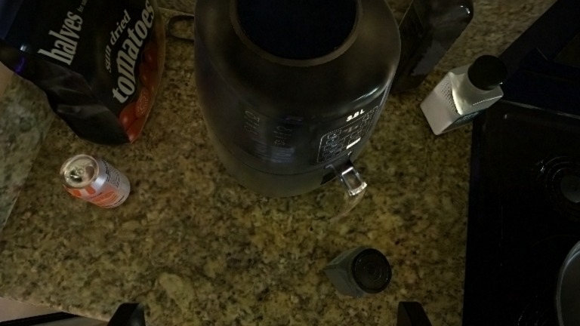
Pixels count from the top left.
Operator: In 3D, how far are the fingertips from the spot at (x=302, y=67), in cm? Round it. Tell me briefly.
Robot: Roughly 28 cm.
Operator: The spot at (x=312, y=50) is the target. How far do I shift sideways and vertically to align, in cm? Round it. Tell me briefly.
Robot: 3 cm right and 10 cm up.
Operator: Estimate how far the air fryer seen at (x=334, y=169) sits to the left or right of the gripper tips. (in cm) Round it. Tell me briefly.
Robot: Something like 7 cm right.
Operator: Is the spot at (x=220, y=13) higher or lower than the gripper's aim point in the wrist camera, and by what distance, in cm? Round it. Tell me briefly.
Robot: 14 cm up.
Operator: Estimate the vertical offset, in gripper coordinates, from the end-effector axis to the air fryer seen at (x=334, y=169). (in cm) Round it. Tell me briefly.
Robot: Shift 5 cm down.
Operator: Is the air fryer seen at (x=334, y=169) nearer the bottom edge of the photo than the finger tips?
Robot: No.
